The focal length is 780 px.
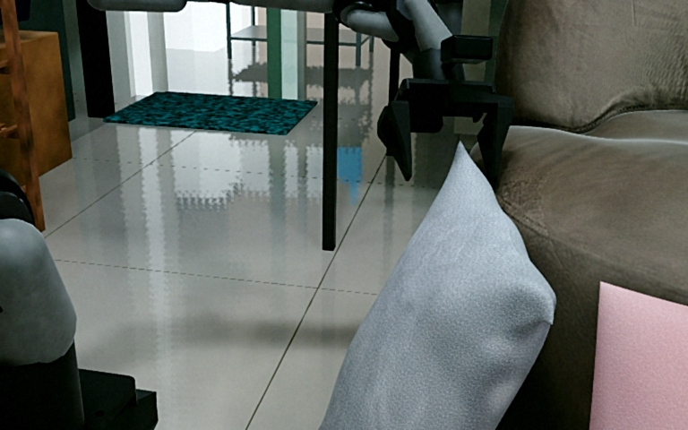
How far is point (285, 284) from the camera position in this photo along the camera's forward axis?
1.43 m

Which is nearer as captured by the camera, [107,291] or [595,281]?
[595,281]

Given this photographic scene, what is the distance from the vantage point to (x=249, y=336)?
1255mm

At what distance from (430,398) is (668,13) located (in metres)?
0.65

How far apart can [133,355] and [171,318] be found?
0.12m

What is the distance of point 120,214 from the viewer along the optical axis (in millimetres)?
1734

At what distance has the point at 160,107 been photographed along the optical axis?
2.60m

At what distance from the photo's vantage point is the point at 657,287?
63.2 cm

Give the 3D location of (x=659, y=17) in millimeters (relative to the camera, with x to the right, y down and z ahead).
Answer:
(410, -257, 1011)

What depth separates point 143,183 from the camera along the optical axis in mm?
1930

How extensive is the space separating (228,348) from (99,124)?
4.703 feet

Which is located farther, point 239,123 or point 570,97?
point 239,123

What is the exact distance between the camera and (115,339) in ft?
4.06

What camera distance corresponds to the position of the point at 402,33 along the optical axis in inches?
33.86

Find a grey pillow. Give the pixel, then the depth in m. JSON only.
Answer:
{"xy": [447, 360], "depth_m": 0.632}

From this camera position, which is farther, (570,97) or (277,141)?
(277,141)

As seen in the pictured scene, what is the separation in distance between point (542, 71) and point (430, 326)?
1.615 feet

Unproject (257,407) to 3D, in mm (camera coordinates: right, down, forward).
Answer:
(-120, 266, 1079)
